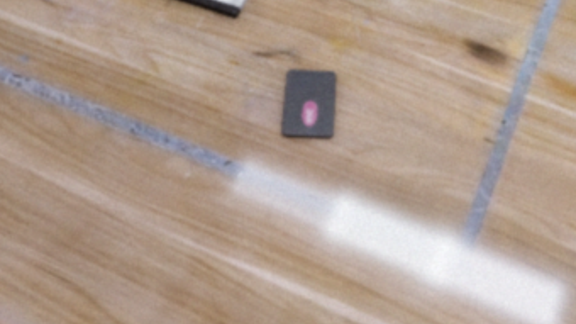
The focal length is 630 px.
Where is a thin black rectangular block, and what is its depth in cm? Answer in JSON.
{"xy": [299, 109], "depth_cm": 79.4}
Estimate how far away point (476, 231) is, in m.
0.72
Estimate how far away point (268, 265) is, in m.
0.69
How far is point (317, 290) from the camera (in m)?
0.68
